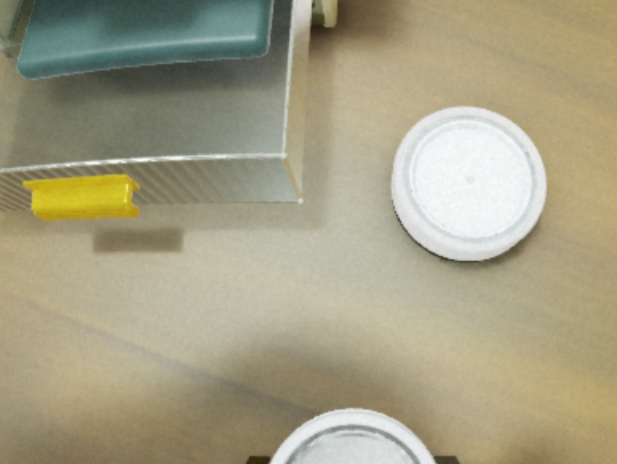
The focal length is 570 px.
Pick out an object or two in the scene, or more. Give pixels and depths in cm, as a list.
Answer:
- white round jar (472, 200): 25.1 cm
- teal rectangular case (147, 20): 27.0 cm

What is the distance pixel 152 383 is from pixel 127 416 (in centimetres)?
2.2

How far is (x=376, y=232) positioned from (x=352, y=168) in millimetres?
35

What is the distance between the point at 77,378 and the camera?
27.1 cm

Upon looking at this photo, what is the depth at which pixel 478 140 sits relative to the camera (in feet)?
0.847

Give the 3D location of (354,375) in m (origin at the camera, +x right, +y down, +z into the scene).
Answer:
(0.021, 0.067, 0.259)

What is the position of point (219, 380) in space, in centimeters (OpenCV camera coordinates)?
(-4.3, 7.0, 26.4)

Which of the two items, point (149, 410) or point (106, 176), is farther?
point (149, 410)

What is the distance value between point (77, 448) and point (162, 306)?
3.46 inches

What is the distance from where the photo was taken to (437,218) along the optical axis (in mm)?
251

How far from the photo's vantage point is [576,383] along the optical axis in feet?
0.810

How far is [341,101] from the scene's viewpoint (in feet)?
0.959

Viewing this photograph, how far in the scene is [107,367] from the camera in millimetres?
271

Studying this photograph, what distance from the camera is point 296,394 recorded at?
25.9cm

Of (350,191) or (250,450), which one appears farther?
(350,191)

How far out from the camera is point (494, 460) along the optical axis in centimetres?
24.3

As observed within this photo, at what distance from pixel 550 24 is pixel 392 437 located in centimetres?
24.9
